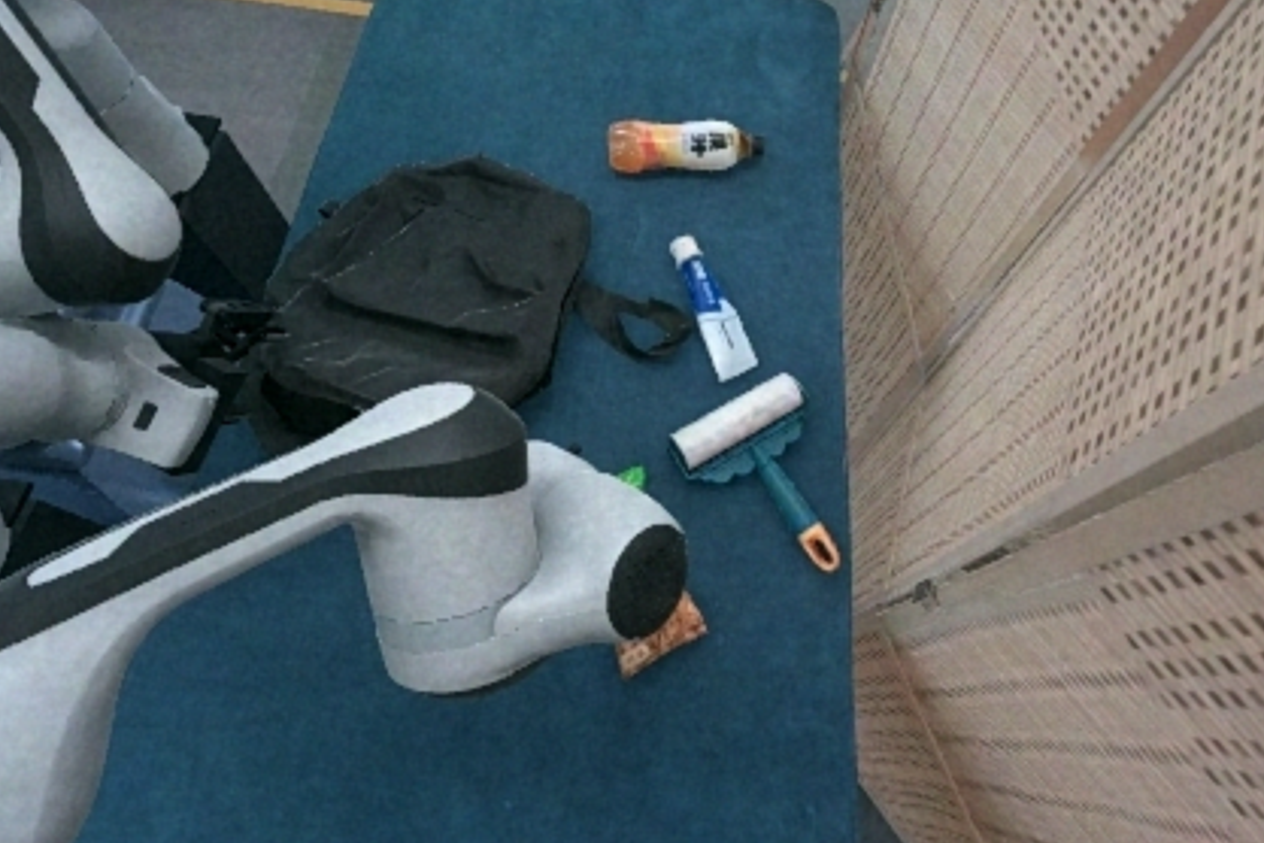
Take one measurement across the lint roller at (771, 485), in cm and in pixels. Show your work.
True span ≈ 20.3 cm
Edges: (726, 403), (815, 563)
Span in pixels = √((815 - 726)² + (563 - 403)²) = 183 px
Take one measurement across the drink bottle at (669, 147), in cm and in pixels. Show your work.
True span ≈ 19.1 cm
Edges: (610, 147), (750, 147)
Span in pixels = 750 - 610 = 140 px
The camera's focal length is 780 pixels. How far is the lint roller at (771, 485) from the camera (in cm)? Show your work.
Depth = focal length × true span / span in pixels = 780 × 20.3 / 183 = 86.5 cm
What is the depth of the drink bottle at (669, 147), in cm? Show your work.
Depth = focal length × true span / span in pixels = 780 × 19.1 / 140 = 106.4 cm
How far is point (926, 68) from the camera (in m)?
1.077
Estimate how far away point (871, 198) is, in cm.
132.4
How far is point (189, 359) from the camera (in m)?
0.636
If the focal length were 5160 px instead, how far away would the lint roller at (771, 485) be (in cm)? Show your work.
Depth = focal length × true span / span in pixels = 5160 × 20.3 / 183 = 572.4 cm
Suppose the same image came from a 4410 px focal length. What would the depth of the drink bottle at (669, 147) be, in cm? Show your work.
Depth = focal length × true span / span in pixels = 4410 × 19.1 / 140 = 601.6 cm
